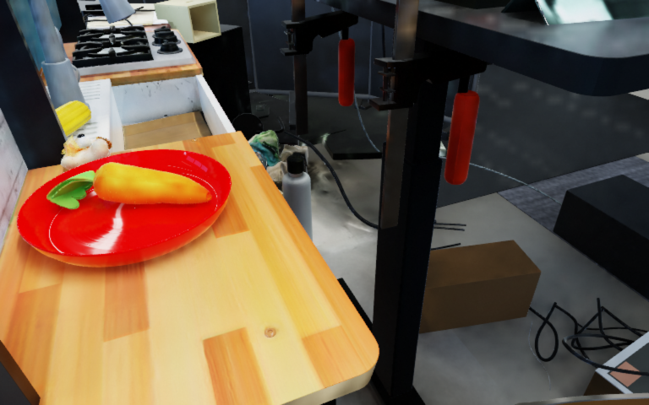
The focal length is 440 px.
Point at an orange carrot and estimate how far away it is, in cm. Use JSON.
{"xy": [149, 182], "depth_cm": 40.7}
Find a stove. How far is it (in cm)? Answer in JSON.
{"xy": [124, 42], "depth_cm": 87.3}
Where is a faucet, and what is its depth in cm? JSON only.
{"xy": [50, 32], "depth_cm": 57.8}
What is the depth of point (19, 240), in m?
0.386
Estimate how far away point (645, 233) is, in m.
1.061
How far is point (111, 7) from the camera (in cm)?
57.5
